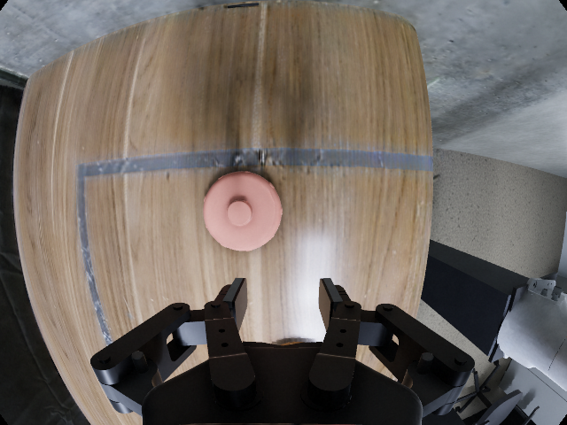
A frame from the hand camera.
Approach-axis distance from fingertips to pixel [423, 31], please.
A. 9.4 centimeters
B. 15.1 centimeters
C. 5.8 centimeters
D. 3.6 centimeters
B
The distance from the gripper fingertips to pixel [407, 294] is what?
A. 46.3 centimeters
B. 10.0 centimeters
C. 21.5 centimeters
C
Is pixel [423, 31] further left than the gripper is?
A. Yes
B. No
B
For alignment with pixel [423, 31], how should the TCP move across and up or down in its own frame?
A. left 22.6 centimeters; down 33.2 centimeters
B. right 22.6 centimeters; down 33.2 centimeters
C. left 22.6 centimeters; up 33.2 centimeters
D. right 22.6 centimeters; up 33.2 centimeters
D
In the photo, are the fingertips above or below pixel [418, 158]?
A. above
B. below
B
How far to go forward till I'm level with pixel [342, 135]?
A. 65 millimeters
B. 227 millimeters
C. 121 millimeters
C
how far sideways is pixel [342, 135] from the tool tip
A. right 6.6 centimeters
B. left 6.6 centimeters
A
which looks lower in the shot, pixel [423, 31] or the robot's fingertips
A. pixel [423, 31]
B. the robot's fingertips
B
